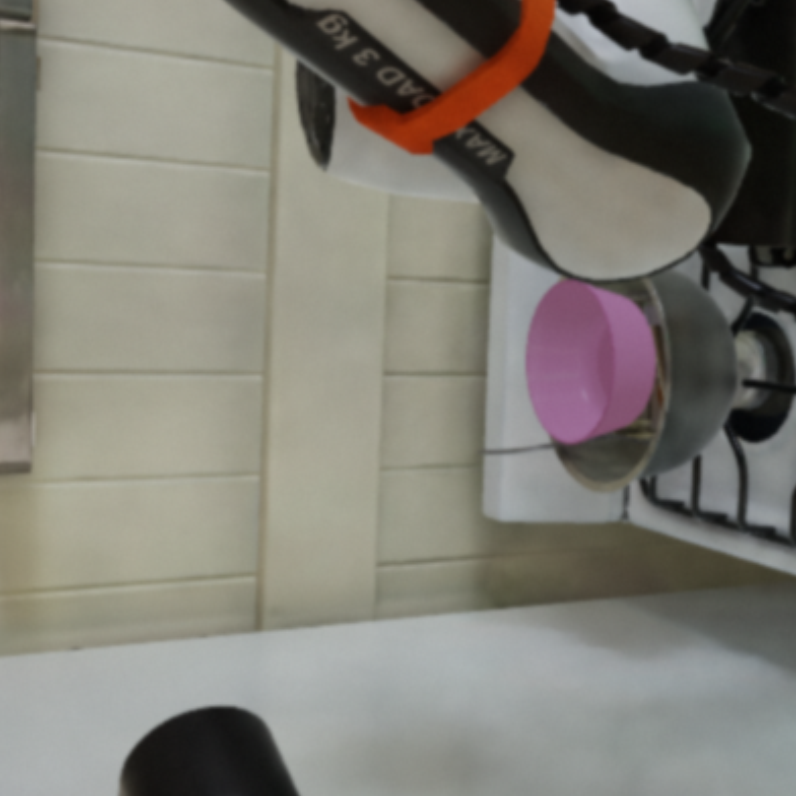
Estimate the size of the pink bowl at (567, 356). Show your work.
Physical span ~ 10.7 cm
Edges: (590, 286), (590, 438)
Span in the image = 438 - 286 = 152 px
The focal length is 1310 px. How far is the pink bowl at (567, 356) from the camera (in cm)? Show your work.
Distance from the camera = focal length * physical span / span in the image = 1310 * 10.7 / 152 = 92.2 cm
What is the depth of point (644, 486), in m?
1.10
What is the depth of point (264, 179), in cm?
107.0
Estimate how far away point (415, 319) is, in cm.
114.9
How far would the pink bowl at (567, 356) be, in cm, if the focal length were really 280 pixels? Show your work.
Distance from the camera = focal length * physical span / span in the image = 280 * 10.7 / 152 = 19.7 cm
